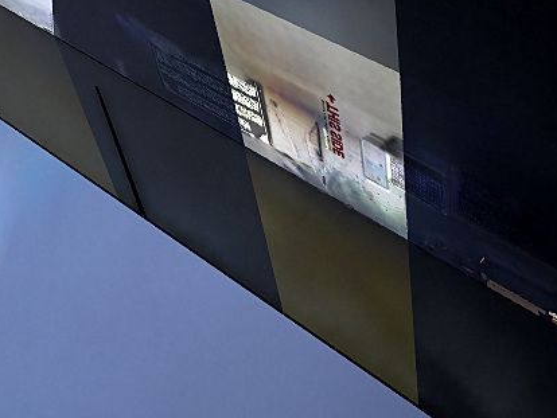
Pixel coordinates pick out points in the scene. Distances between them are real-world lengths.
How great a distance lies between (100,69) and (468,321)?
1277mm

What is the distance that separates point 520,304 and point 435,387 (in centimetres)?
62.7

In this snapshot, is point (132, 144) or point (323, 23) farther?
point (132, 144)

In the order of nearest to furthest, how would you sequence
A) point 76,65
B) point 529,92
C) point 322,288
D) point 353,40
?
1. point 529,92
2. point 353,40
3. point 322,288
4. point 76,65

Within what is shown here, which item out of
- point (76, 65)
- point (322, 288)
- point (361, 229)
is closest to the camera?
point (361, 229)

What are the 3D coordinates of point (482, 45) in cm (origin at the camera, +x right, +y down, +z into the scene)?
(33.3, -26.8, 158.0)

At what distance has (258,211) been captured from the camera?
2.629 m

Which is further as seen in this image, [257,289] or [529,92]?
[257,289]

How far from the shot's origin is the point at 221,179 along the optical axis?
104.94 inches

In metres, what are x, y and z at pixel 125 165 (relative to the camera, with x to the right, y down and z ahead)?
(-0.496, -0.140, 3.121)

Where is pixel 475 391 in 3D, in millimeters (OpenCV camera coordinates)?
(488, 453, 2418)

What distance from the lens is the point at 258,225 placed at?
2.687 meters

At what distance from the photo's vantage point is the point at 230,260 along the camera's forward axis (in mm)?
3016

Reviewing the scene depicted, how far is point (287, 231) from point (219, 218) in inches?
13.26

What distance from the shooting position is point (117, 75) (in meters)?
2.704

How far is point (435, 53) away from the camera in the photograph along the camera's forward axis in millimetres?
1676

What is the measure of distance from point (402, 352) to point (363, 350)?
193 millimetres

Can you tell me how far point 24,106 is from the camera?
3.477 m

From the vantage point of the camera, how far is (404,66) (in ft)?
5.778

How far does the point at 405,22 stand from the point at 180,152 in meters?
1.188

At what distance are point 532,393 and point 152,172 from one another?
1.352 meters

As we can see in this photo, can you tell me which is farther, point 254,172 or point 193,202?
point 193,202

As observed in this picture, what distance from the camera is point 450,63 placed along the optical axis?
166.7 centimetres
